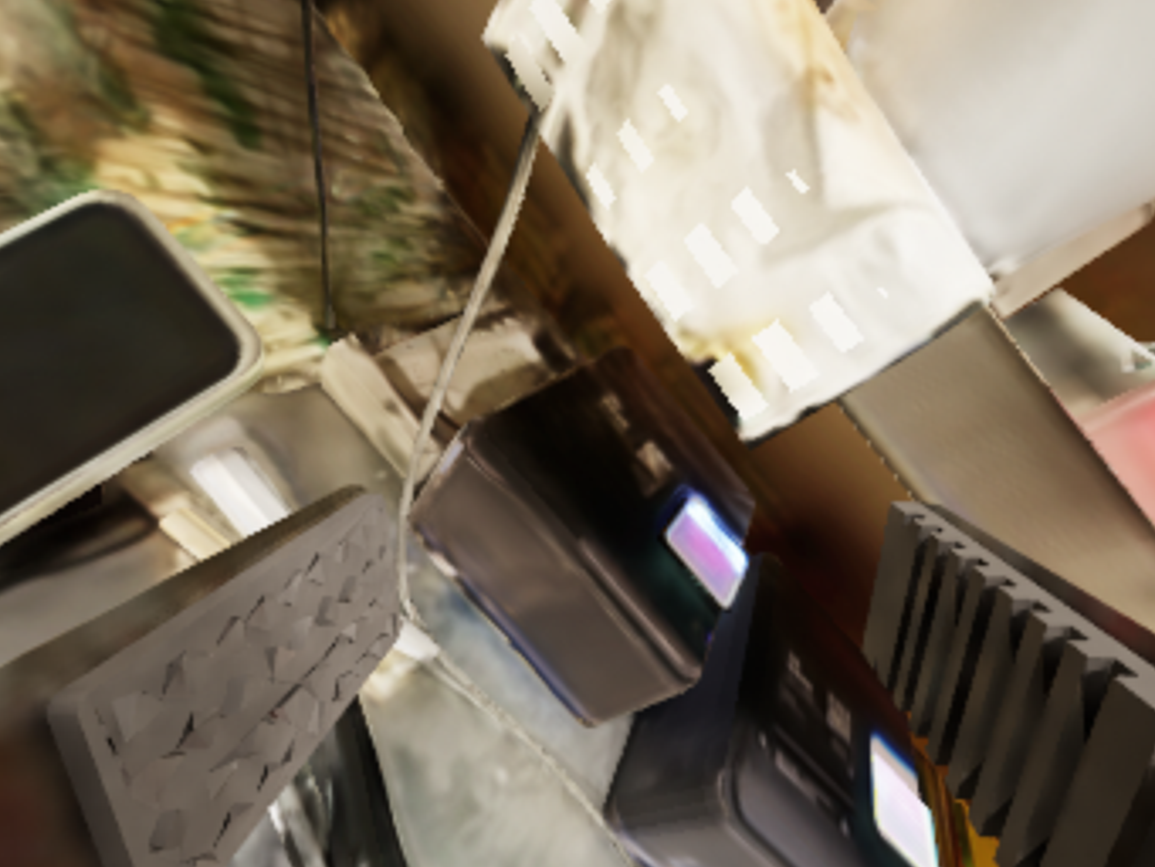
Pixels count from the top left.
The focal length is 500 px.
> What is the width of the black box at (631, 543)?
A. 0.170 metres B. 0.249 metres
A
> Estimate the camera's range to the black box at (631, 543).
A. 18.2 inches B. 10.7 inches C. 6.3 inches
B
